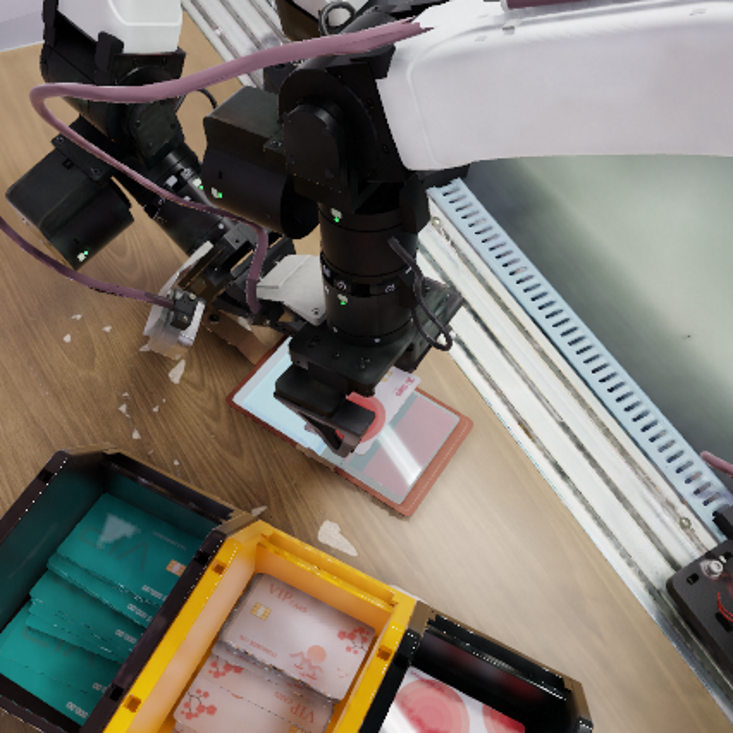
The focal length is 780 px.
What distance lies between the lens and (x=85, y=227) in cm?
56.6

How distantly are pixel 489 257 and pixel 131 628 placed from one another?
45.0 centimetres

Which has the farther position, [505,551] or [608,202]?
[608,202]

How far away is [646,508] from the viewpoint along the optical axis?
0.61 m

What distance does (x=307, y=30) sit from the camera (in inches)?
25.81

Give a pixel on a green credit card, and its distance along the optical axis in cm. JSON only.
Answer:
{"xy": [157, 546], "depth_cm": 52.7}

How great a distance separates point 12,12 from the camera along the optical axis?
0.86 meters

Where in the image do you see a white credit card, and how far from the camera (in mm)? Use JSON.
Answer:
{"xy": [276, 623], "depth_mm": 504}

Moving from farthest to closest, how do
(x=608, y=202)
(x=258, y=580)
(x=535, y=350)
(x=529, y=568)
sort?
(x=608, y=202) → (x=535, y=350) → (x=529, y=568) → (x=258, y=580)

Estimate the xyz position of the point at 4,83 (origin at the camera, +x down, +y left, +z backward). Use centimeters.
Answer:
(-27.0, 34.8, -78.7)

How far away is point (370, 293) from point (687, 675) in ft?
1.16

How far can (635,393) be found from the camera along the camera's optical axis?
67.1 centimetres

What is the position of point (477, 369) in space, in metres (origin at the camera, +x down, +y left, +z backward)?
(0.003, -0.095, -0.674)

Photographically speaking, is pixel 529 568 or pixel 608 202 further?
pixel 608 202

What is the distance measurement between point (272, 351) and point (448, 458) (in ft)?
0.55

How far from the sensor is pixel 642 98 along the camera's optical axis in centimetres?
29.5

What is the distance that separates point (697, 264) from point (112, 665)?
633 millimetres

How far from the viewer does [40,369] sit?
612mm

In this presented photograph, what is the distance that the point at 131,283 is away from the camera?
671mm
